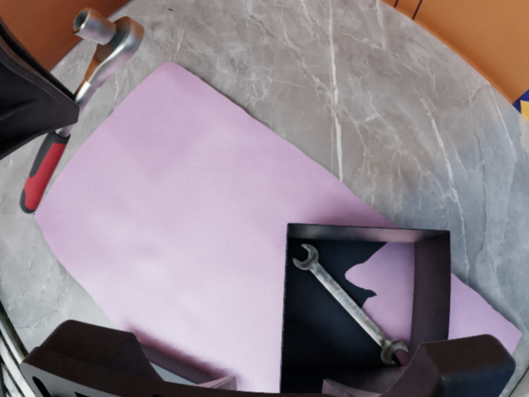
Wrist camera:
Figure out the distance from the fingertips to the silver open-end wrench @ x=364, y=318. No need to be exact. Answer: Looks like 5 inches.
Relative move from jaws to the spot at x=412, y=54? No need to be exact. Answer: That's 7 inches to the right, 9 inches up and 11 inches forward.
aligned with the spot at x=257, y=308 within 0.7 inches? Answer: no
Robot, is the spot at x=258, y=128 under 21 inches from your finger tips? Answer: yes
